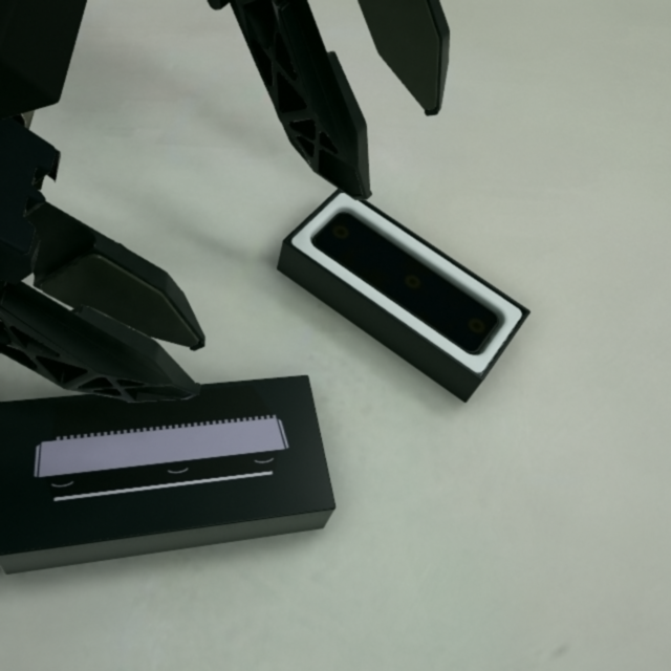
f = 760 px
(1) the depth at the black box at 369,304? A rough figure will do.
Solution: 32 centimetres
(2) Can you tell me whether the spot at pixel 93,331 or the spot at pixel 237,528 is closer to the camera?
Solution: The spot at pixel 93,331
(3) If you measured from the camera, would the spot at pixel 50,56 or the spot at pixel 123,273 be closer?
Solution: The spot at pixel 50,56
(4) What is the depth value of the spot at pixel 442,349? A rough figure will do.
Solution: 31 centimetres
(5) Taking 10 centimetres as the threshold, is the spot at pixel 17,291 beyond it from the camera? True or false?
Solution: True
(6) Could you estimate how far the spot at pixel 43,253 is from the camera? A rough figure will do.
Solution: 21 centimetres
